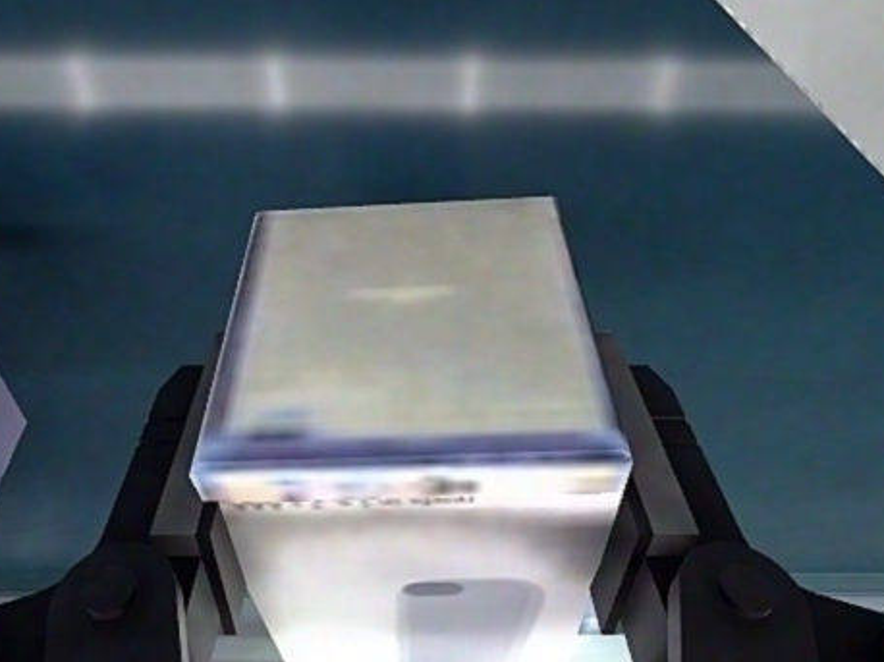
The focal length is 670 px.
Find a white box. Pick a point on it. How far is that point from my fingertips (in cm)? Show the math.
Where the fingertips would meet: pixel (413, 392), depth ≈ 10.6 cm
White box: pixel (479, 400), depth ≈ 7.6 cm
Forward = object depth − fingertip depth = 7.6 − 10.6 = -3.0 cm
Right of the fingertips ≈ 0.6 cm
Down from the fingertips ≈ -0.3 cm
Straight-line distance = √(forward² + right² + down²) = √((-3.0)² + 0.6² + (-0.3)²) = 3.1 cm
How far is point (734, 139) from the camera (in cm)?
18.3
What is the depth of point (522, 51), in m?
0.17
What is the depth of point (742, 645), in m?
0.06
